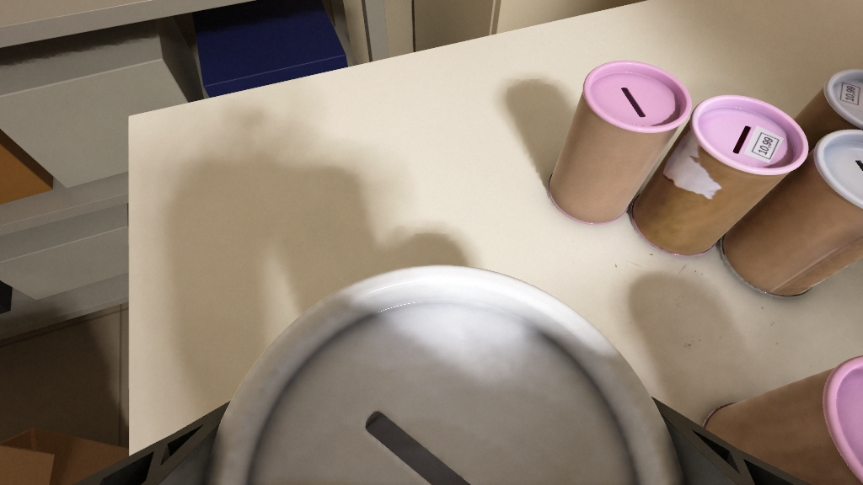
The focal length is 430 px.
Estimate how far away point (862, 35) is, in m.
0.521
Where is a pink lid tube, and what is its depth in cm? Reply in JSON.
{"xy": [593, 165], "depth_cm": 32.1}
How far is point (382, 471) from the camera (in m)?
0.071
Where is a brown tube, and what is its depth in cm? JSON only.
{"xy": [688, 184], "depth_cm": 30.4}
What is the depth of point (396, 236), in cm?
36.7
